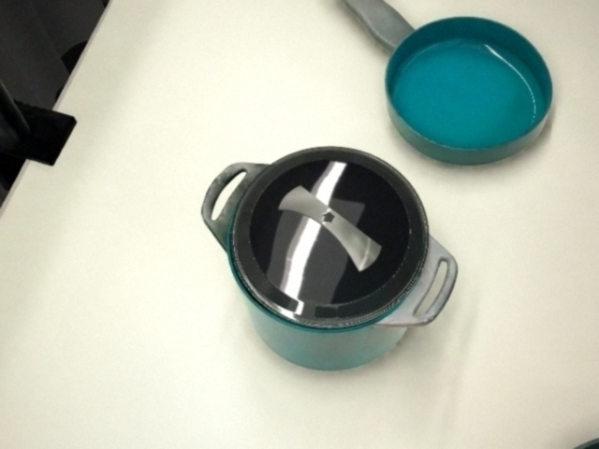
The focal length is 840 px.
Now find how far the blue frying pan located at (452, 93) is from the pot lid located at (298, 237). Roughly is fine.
21 cm.
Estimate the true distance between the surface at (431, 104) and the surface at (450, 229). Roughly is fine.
10 cm.
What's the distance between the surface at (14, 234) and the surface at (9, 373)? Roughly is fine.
10 cm.
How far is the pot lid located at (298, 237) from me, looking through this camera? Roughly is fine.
46 cm.
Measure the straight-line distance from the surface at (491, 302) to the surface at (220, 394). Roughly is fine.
18 cm.
